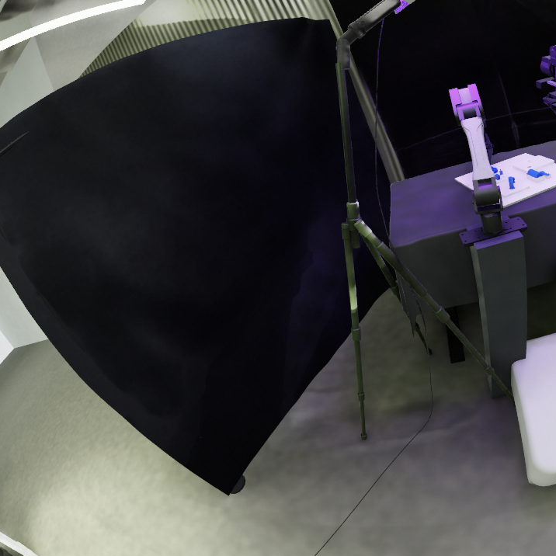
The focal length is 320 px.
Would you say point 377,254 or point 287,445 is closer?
point 377,254

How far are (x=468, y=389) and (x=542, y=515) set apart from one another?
64.9 centimetres

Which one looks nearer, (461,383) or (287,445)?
(461,383)

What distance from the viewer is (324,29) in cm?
134.2

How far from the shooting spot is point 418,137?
1.541 meters

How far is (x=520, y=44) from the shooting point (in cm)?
104.9

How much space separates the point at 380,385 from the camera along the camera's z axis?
1.414 meters

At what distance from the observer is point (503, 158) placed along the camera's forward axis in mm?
1073

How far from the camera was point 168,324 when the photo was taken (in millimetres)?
1148

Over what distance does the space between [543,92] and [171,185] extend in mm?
2068

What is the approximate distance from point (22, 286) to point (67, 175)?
38.1cm

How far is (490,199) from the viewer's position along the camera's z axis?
679 mm

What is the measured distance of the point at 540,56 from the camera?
3.394 feet

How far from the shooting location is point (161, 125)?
3.487 feet

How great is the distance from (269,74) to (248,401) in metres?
1.516

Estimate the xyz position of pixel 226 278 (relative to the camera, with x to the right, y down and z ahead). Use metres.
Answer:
(-0.214, 0.002, 1.308)

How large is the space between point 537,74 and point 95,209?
90.82 inches

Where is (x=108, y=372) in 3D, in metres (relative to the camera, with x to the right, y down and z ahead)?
(-0.594, 0.326, 0.968)

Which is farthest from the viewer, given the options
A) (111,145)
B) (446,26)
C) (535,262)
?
(446,26)

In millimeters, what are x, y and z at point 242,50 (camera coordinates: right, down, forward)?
(-195, -1015, 1177)

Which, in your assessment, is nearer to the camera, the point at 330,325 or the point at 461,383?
the point at 461,383

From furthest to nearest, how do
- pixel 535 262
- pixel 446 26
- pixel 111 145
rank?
pixel 446 26 → pixel 111 145 → pixel 535 262

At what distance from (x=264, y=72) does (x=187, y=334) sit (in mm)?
1195
